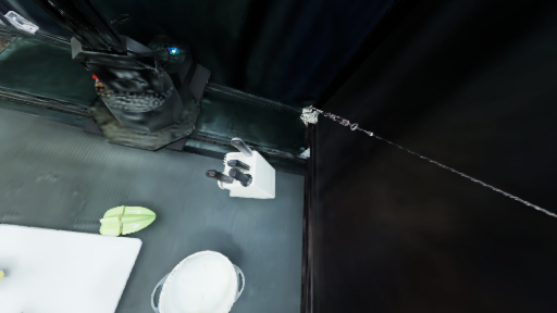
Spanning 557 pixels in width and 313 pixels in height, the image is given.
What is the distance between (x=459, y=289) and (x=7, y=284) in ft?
1.972

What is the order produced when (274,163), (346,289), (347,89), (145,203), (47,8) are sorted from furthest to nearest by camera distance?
(274,163) → (347,89) → (145,203) → (346,289) → (47,8)

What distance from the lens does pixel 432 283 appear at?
0.186 metres

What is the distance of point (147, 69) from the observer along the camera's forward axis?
28.8 cm

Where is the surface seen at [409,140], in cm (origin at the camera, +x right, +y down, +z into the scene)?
(18.9, -2.3, 24.3)

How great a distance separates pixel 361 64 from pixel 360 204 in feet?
1.019

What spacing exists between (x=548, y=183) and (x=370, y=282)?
0.729 ft

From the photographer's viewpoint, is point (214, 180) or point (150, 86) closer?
point (150, 86)

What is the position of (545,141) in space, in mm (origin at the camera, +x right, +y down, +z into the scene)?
(216, -12, 136)

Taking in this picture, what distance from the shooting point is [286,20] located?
0.324 meters

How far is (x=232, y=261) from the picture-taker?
0.365 m

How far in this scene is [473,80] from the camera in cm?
18.8

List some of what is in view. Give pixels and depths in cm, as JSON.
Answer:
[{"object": "cream container", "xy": [188, 292], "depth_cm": 32.2}, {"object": "toy knife", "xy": [240, 144], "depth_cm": 28.1}, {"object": "black-handled utensil", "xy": [235, 173], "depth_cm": 25.7}]

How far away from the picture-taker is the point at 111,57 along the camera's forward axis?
0.792 ft

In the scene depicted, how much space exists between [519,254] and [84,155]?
25.10 inches

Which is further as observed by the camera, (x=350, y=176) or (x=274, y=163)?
(x=274, y=163)

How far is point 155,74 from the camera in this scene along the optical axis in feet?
0.979

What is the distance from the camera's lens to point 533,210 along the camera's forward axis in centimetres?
13.5
